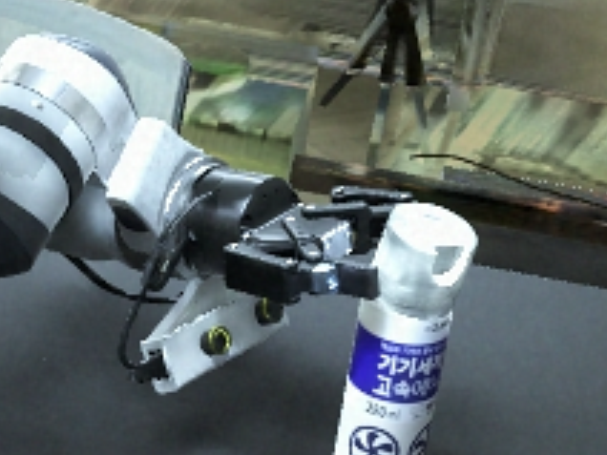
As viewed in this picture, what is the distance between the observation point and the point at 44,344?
4.941 feet

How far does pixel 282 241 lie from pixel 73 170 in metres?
0.15

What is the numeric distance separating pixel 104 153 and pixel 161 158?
0.191ft

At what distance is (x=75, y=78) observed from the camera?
1341 mm

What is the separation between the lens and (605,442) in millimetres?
1492

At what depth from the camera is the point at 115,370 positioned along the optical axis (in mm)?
1486

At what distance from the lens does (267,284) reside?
1269mm

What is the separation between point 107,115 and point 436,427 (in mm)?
342

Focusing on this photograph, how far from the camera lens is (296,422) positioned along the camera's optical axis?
4.774ft

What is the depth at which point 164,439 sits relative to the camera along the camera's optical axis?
1.41 m

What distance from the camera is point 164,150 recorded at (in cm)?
133.4

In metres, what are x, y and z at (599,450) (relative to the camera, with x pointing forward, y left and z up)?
(1.479, -0.217, -0.164)

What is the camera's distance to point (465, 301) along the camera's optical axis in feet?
5.48

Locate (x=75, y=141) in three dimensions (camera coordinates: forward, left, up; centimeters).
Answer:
(133.4, 15.1, 5.7)

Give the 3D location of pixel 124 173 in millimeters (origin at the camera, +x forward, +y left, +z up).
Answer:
(1317, 117, 36)
